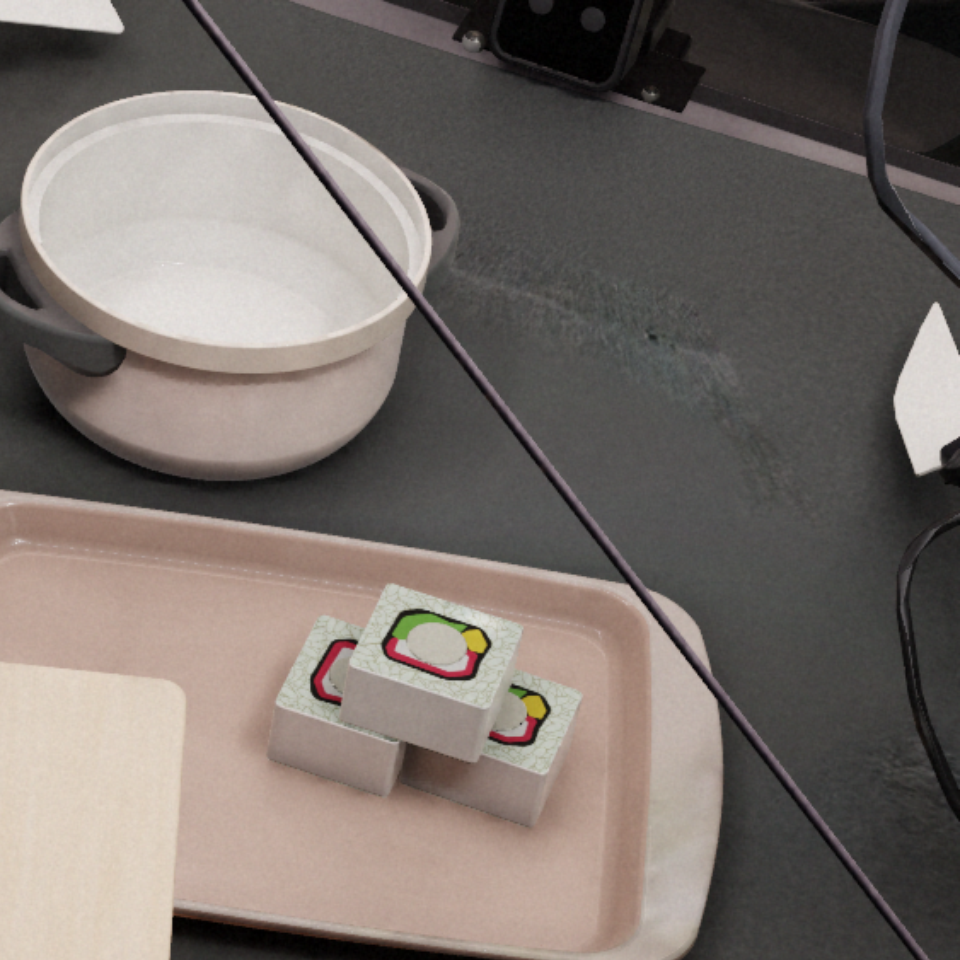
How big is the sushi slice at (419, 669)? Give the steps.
Actual span ≈ 4.3 cm
Edge pixels: (354, 648), (505, 697)
Apparent span = √((505 - 354)² + (697 - 648)²) = 159 px
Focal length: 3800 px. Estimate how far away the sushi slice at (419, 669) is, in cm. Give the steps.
Distance = focal length · actual span / apparent span = 3800 · 4.3 / 159 = 102.8 cm
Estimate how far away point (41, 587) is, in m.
1.052
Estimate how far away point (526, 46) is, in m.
1.254
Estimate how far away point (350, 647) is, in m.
1.018
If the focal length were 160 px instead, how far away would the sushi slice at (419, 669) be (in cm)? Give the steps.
Distance = focal length · actual span / apparent span = 160 · 4.3 / 159 = 4.3 cm
